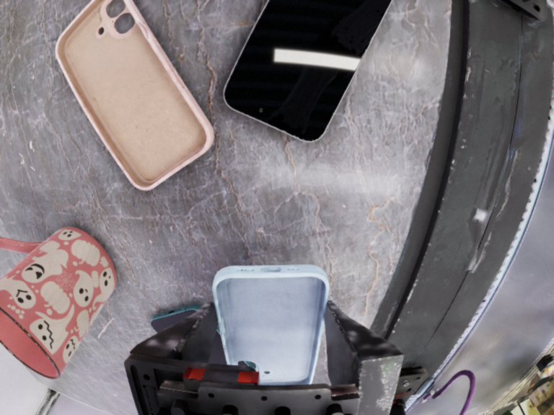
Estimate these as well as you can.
viewer distance to the pink phone case at (121, 92) - 16.2 cm
the pink patterned mug at (80, 275) z distance from camera - 17.8 cm
direct distance the pink patterned mug at (80, 275)–the pink phone case at (121, 92) - 14.8 cm
spatial distance the black phone at (277, 91) to the light blue phone case at (287, 300) - 13.9 cm
